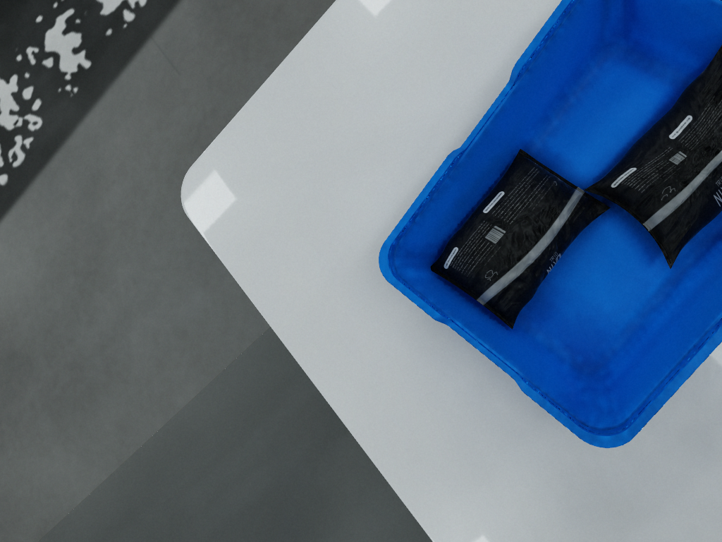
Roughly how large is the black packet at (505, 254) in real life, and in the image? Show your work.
Actual size ~ 13.1 cm
Endpoints: (472, 297), (565, 178)
Size in pixels = sqrt((565 - 472)**2 + (297 - 178)**2) = 151 px
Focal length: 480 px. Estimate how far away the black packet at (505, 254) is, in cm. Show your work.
Distance from the camera = focal length * actual size / size in pixels = 480 * 13.1 / 151 = 41.6 cm
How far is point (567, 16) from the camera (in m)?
0.387
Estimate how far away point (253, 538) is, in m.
1.358
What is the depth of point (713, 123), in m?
0.364
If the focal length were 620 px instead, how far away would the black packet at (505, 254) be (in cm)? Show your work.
Distance from the camera = focal length * actual size / size in pixels = 620 * 13.1 / 151 = 53.8 cm
